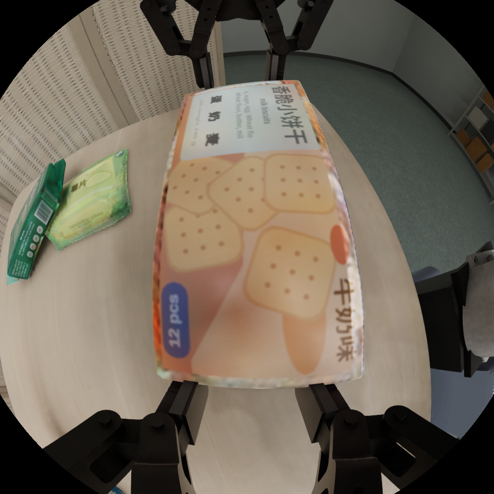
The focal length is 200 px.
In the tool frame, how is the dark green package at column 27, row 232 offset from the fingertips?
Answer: It's 280 millimetres left, 86 millimetres up and 58 millimetres forward in the gripper's frame.
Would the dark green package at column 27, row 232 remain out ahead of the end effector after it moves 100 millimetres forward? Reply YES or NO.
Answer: NO
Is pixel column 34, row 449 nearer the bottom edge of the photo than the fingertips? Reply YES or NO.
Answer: YES.
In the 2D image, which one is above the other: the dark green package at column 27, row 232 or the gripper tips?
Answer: In the 2D image, the dark green package at column 27, row 232 is above the gripper tips.
